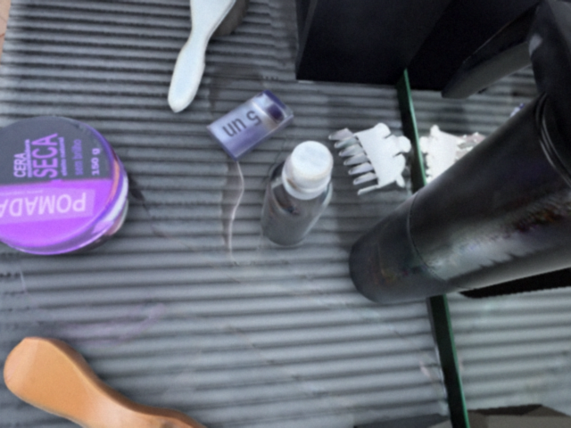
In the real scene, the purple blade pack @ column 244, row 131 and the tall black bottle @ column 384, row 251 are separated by 0.135 m, point to point.
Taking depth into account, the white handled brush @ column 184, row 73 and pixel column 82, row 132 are 0.093 m apart.
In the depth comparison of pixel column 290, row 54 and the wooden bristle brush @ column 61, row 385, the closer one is the wooden bristle brush @ column 61, row 385.
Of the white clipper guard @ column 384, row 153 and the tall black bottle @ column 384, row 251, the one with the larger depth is the white clipper guard.
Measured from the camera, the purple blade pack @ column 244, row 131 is 0.269 m away.
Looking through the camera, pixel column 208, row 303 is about 0.239 m away.
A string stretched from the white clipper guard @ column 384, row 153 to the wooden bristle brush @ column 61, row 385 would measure 0.249 m.
